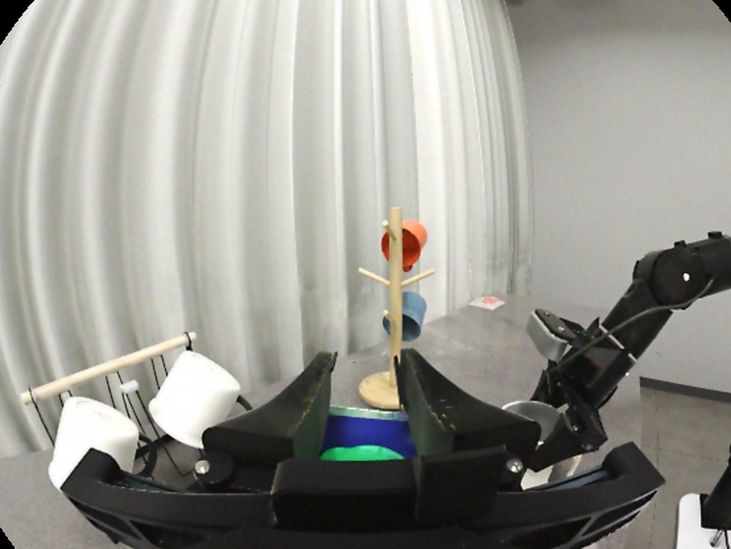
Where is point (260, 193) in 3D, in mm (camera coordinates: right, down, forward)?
(-203, -158, 556)

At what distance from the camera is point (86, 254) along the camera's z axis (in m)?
0.35

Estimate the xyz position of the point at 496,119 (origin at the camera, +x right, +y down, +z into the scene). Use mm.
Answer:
(651, -785, 1304)

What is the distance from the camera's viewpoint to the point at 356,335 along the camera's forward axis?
0.86 m

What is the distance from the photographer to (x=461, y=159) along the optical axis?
1.03m

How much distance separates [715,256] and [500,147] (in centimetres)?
137.1

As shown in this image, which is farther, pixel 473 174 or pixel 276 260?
pixel 473 174

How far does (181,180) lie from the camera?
0.45 metres

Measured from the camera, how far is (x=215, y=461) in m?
0.05

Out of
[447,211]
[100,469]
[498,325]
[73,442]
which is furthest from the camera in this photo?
[447,211]

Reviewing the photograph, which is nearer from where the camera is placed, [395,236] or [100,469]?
[100,469]

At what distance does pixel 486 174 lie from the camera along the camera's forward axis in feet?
4.04

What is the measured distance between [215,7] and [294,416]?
77.8 centimetres

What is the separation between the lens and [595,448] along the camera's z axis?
6.84 inches

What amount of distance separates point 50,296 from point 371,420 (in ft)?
1.78

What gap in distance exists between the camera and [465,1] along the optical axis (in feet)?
3.52

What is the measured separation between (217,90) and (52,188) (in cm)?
35.1
